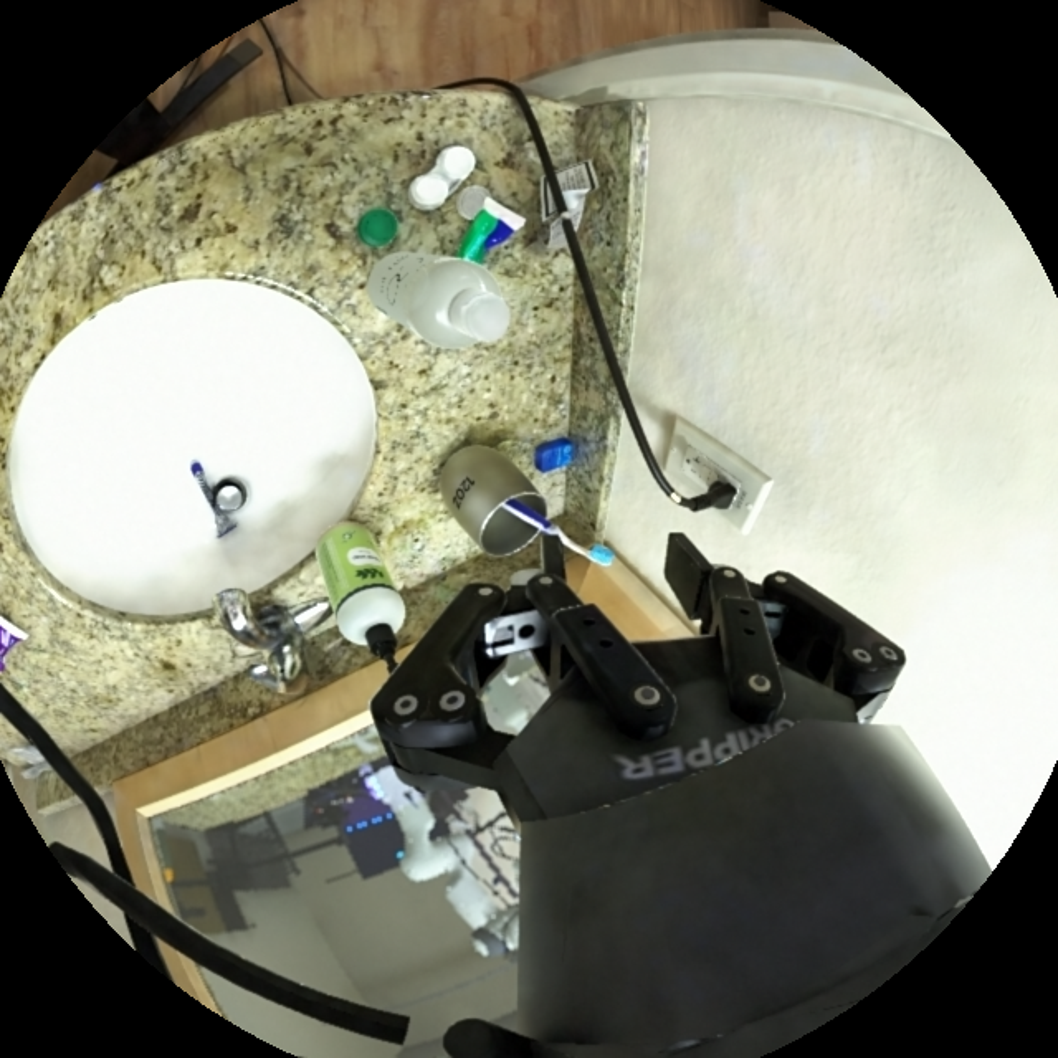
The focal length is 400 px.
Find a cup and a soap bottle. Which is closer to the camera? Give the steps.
Cup: at (471, 500), depth ≈ 36.9 cm
Soap bottle: at (372, 599), depth ≈ 32.7 cm
Comparison: 32.7 < 36.9
Closer: soap bottle
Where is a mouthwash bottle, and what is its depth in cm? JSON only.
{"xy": [399, 290], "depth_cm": 20.4}
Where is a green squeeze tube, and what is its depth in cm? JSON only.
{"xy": [498, 222], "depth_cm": 26.1}
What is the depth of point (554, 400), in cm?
46.1
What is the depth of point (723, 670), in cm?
8.2
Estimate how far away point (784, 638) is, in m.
0.118
